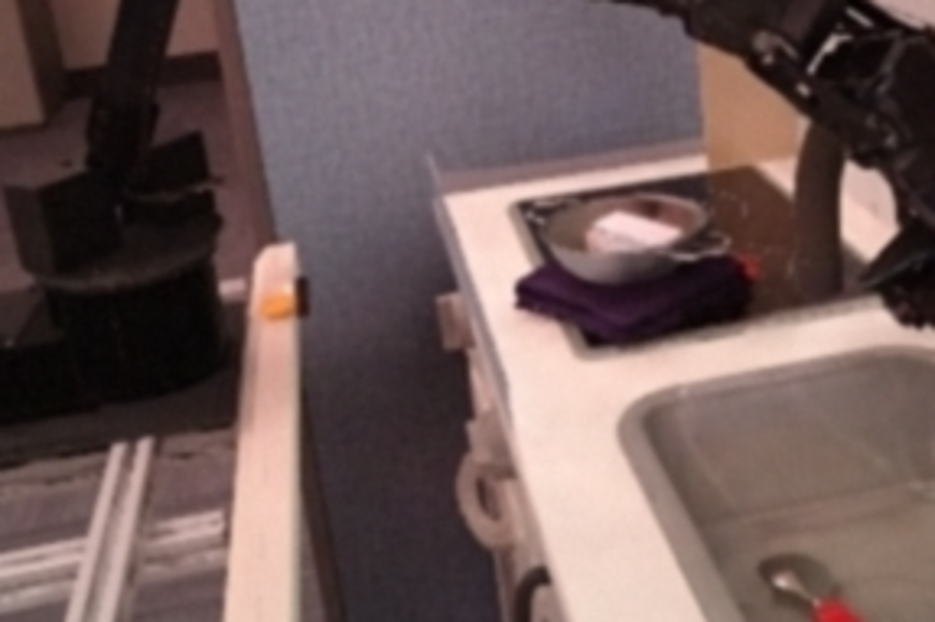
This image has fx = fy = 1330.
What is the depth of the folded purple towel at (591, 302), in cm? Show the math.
Actual size: about 12.8 cm
Opposite edges: (515, 305), (732, 297)
Size in pixels = sqrt((732 - 515)^2 + (305 - 297)^2) = 217 px
Distance from the camera = focal length * actual size / size in pixels = 1330 * 12.8 / 217 = 78.5 cm
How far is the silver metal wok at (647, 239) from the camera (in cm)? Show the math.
Actual size: about 10.8 cm
Opposite edges: (540, 239), (728, 239)
Size in pixels = 728 - 540 = 188 px
Distance from the camera = focal length * actual size / size in pixels = 1330 * 10.8 / 188 = 76.4 cm
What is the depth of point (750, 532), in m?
0.666
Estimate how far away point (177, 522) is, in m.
0.636
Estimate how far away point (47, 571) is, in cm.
61.2
